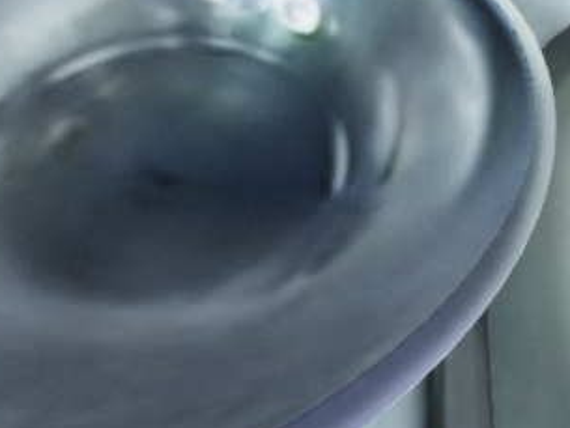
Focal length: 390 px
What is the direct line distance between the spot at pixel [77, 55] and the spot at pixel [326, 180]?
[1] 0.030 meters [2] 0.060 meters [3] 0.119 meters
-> [3] 0.119 meters
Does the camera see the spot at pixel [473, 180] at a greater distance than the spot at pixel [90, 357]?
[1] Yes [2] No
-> [2] No
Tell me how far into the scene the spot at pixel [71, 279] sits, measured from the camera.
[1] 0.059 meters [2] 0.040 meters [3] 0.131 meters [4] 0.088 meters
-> [3] 0.131 meters
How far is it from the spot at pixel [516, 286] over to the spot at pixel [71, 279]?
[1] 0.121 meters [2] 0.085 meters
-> [1] 0.121 meters
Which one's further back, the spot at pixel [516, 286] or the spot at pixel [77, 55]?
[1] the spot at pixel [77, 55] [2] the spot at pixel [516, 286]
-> [1] the spot at pixel [77, 55]
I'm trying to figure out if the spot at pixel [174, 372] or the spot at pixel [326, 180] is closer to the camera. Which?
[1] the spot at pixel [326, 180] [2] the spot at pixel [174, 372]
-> [2] the spot at pixel [174, 372]
